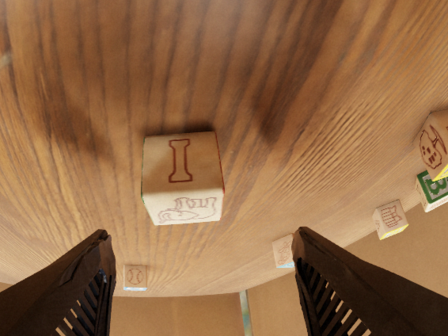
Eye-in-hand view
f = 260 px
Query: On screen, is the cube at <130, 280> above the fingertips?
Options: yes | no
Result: no
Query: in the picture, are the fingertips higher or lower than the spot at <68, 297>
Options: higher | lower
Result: higher
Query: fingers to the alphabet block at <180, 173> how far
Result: 2.8 centimeters.
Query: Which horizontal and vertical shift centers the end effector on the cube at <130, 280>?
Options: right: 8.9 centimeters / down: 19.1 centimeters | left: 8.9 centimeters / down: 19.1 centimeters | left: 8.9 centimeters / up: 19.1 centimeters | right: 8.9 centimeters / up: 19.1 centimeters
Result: left: 8.9 centimeters / down: 19.1 centimeters
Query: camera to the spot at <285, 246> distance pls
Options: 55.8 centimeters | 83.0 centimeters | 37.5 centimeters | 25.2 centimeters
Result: 25.2 centimeters
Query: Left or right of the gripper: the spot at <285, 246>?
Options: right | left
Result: right
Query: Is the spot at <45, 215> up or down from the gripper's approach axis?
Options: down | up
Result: down
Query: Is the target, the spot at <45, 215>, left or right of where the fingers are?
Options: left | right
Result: left
